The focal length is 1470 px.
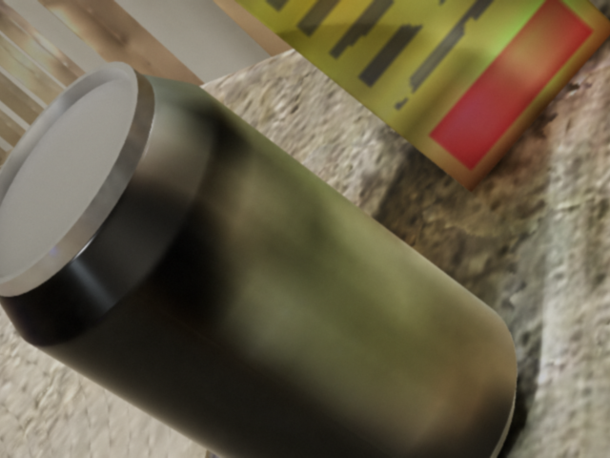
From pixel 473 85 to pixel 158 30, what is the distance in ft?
4.66

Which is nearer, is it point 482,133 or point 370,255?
point 370,255

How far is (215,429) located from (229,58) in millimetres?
1554

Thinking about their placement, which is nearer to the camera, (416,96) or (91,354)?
(91,354)

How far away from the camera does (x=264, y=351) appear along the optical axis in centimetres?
30.3

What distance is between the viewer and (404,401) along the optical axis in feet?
1.05

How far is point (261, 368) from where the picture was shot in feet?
1.00

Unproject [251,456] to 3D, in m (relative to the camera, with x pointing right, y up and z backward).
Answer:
(-0.012, -0.050, -0.324)

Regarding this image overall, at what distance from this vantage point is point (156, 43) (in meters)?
1.05

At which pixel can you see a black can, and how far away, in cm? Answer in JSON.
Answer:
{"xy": [171, 209], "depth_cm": 28.7}

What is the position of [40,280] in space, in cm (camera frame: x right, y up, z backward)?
(-5.2, -1.0, -29.0)

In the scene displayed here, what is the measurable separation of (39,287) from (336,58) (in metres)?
0.12

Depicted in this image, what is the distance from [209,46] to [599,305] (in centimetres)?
151.3

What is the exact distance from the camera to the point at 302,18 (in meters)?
0.37

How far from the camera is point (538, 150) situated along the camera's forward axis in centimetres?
39.8

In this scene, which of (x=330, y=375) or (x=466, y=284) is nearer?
(x=330, y=375)

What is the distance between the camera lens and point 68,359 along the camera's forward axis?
12.00 inches

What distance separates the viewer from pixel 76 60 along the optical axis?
1696mm
